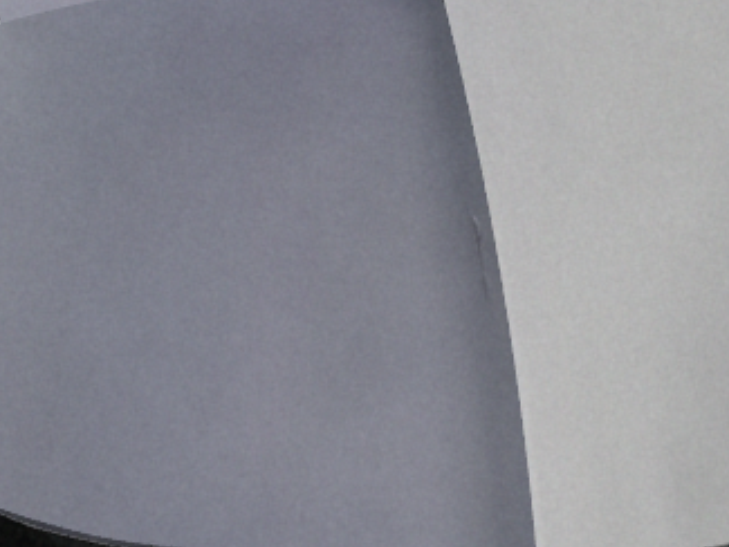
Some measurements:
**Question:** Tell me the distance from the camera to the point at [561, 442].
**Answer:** 26.8 cm.

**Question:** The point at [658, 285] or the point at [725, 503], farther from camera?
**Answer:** The point at [658, 285].

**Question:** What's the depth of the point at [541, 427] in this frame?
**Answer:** 30.1 cm.

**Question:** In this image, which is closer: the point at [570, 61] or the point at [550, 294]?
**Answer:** The point at [570, 61].

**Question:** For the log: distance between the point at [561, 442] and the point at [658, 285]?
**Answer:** 14.3 cm.

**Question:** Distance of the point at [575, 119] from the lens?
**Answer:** 24.5 cm.

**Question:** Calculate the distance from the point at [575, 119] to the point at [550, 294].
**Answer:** 11.9 cm.

